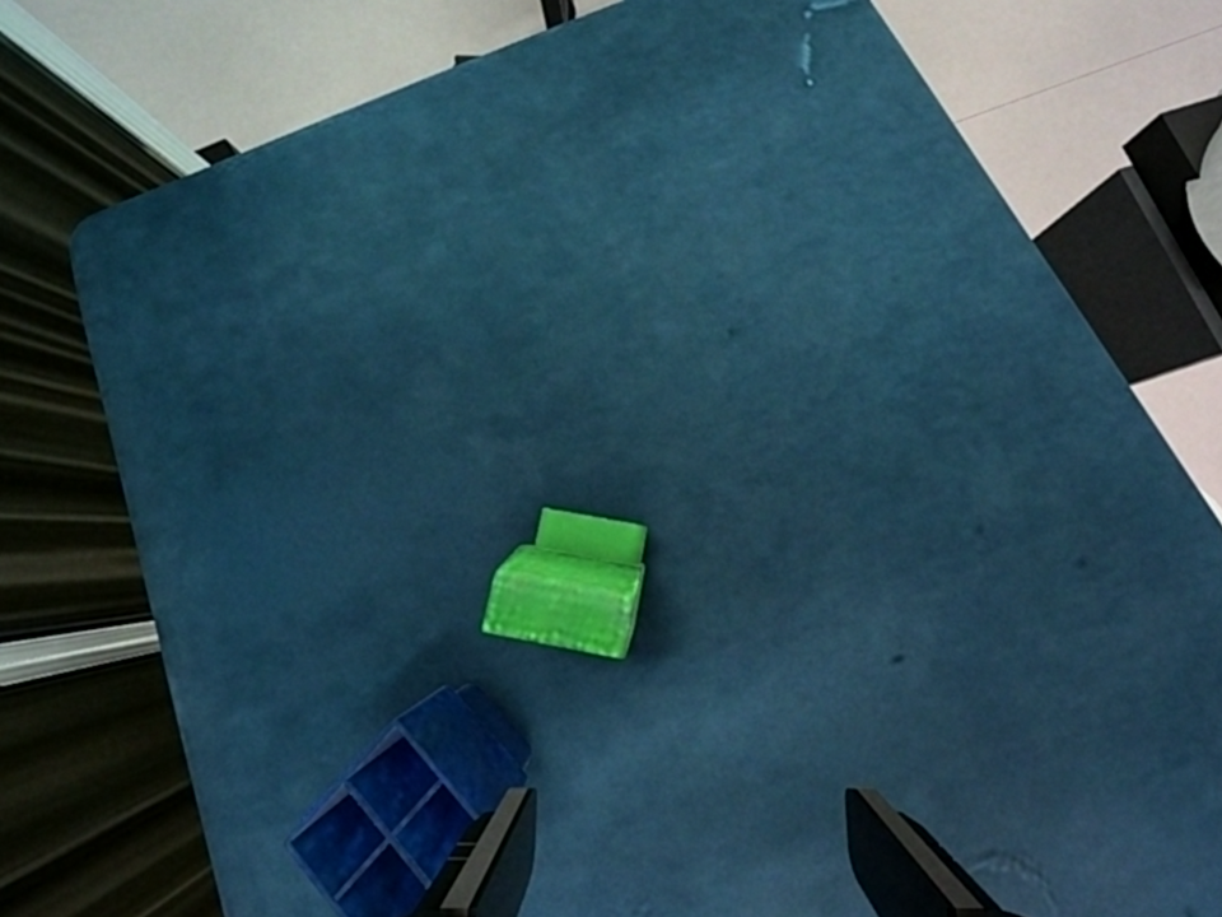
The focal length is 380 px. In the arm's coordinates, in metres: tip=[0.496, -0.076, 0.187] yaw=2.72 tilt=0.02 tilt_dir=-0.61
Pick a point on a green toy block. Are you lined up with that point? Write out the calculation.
Green toy block: at (568, 586)
Spot straight below the gripper: (674, 678)
Offset right in the picture ≈ -0.048 m
Offset up in the picture ≈ 0.058 m
Picture right, in the arm's axes = (cos(yaw), sin(yaw)) = (cos(2.72), sin(2.72)) = (-0.912, 0.409)
Picture up, in the arm's axes = (-sin(yaw), cos(yaw)) = (-0.409, -0.912)
Move = offset right × picture right + offset up × picture up = -0.048 × (-0.912, 0.409) + 0.058 × (-0.409, -0.912) = (0.020, -0.073) m
Goal = tip + move = (0.496, -0.076) + (0.020, -0.073) = (0.516, -0.149) m
Length of the move = √(0.020² + (-0.073)²) = 0.076 m
Lined up (within 0.02 m)? 0.076 ≥ 0.02, so no
